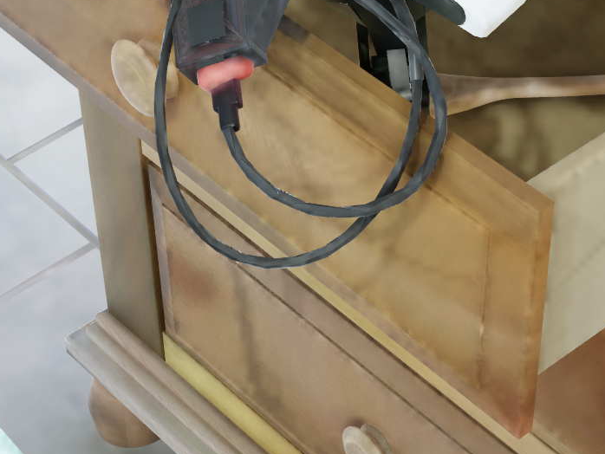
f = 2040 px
I'd like the distance from the camera to the wooden spoon at pixel 478,90. Give it in cm. Roughly is fine. 113
I'd like the distance from the camera to the spot at pixel 315,161. Give it in cm. Roughly is fine. 101
I'd like the distance from the camera to the spot at pixel 51,74. Give it in cm. Roughly is fine. 217
I'd like the distance from the camera to the spot at pixel 479,378. Give it in cm. Roughly is fine. 98
